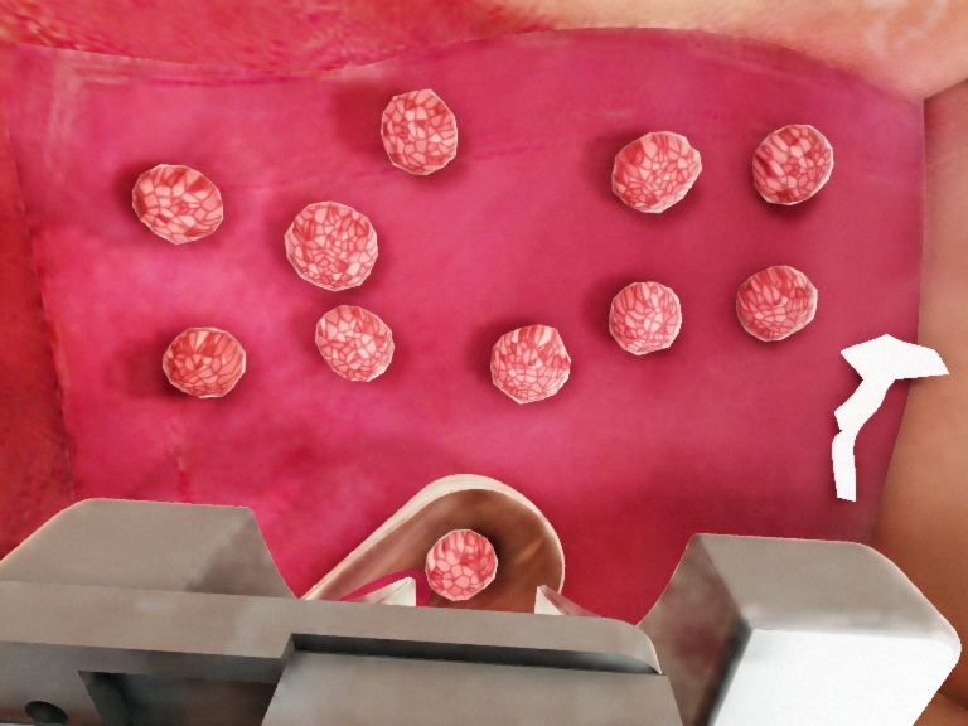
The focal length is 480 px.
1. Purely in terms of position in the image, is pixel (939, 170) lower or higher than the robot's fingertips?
Higher.
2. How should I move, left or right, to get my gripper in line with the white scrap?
right
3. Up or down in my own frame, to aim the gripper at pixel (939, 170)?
up
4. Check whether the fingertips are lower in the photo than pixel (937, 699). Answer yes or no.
No.
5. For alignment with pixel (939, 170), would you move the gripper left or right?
right
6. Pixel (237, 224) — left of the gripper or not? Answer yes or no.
Yes.
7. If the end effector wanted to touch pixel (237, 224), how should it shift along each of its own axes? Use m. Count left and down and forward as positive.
(0.091, -0.100, 0.072)
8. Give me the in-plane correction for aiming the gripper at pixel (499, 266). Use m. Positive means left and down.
(-0.006, -0.085)
